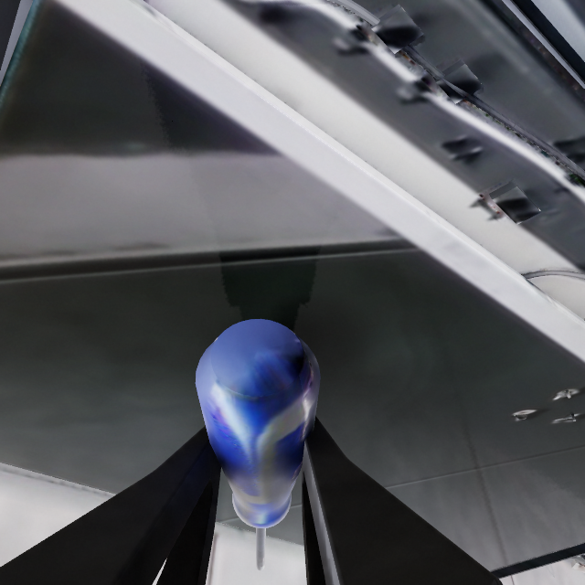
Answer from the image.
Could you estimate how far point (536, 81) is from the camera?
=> approximately 100mm
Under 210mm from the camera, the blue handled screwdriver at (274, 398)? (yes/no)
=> yes
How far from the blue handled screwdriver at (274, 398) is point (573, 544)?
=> approximately 260mm
